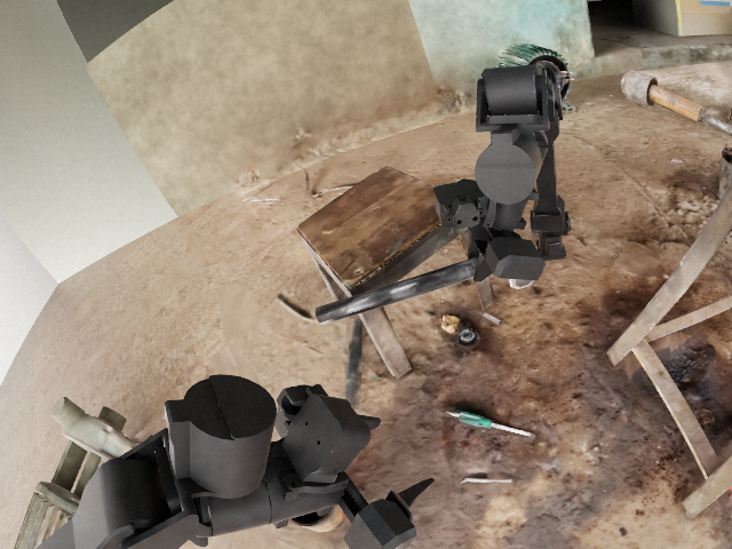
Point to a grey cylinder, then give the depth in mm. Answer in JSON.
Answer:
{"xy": [639, 80], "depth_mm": 1105}

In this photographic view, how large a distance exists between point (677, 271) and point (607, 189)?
0.640 m

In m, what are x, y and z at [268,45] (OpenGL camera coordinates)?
(-0.424, 0.994, -1.356)

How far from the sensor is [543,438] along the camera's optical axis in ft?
1.724

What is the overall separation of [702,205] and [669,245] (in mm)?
245

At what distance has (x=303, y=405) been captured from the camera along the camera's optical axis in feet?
0.875

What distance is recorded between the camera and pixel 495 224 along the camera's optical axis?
16.20 inches

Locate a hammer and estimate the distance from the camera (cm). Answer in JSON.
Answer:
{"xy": [341, 309], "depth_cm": 50.9}

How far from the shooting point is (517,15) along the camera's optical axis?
130.8 centimetres

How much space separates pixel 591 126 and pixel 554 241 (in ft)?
2.543

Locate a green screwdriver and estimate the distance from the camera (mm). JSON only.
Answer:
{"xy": [483, 422], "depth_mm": 576}

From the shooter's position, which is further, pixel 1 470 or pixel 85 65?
pixel 85 65

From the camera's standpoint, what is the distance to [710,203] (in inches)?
27.74

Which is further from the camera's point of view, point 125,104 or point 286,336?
point 125,104

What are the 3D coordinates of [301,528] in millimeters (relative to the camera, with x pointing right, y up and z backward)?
(-114, -450, -542)

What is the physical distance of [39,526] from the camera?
0.429 m

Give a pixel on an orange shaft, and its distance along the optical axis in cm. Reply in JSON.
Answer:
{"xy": [691, 106], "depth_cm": 95.6}

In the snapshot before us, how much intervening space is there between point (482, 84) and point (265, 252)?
1.014m

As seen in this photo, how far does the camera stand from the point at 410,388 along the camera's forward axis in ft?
2.269

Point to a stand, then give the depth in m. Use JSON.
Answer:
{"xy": [713, 231], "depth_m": 0.287}

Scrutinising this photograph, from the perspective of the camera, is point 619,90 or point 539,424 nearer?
point 539,424

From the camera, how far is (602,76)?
1478mm
